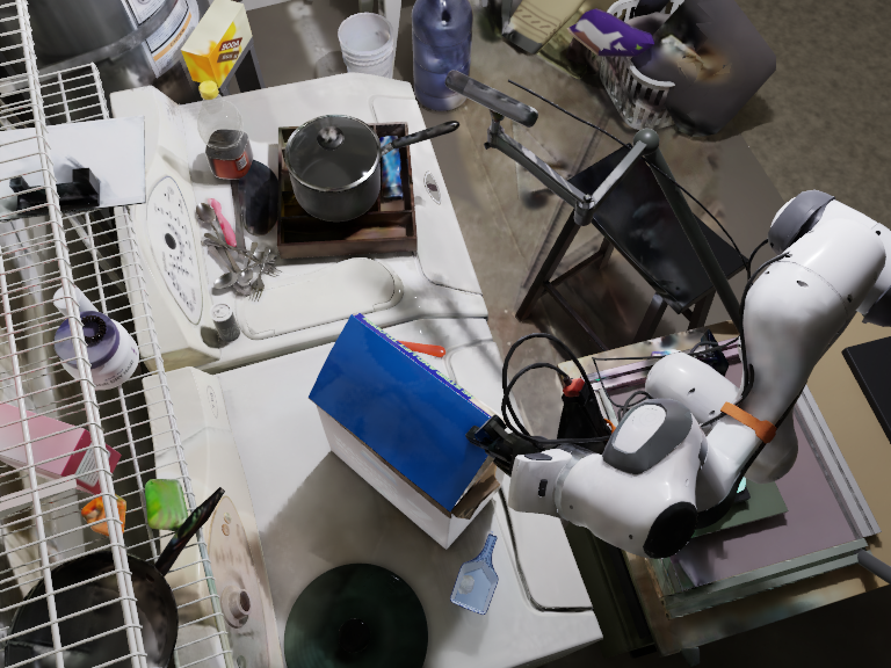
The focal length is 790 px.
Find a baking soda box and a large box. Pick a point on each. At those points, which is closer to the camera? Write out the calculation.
Baking soda box: pixel (216, 34), depth ≈ 179.8 cm
Large box: pixel (429, 474), depth ≈ 116.5 cm
Comparison: 116.5 < 179.8
Closer to the camera: large box
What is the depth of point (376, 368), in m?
1.176
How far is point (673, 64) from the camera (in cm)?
265.2
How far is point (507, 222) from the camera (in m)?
2.791
